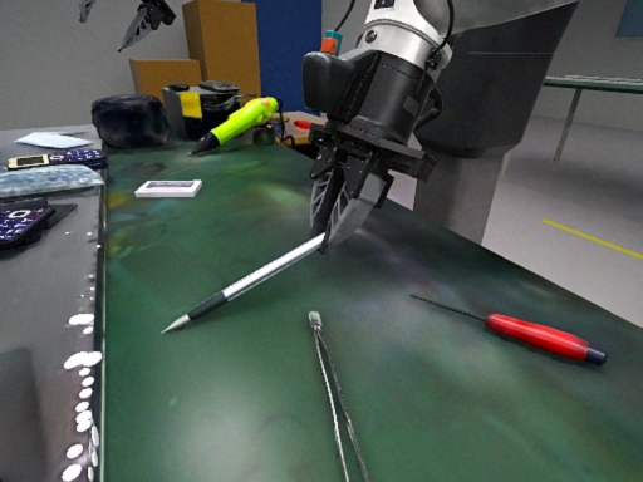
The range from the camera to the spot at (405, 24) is 10.6 inches.
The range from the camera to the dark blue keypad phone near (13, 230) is 13.2 inches.
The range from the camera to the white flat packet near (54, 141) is 26.9 inches.
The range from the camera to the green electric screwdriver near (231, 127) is 29.6 inches.
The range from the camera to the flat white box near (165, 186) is 21.3 inches.
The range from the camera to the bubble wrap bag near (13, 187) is 17.0 inches.
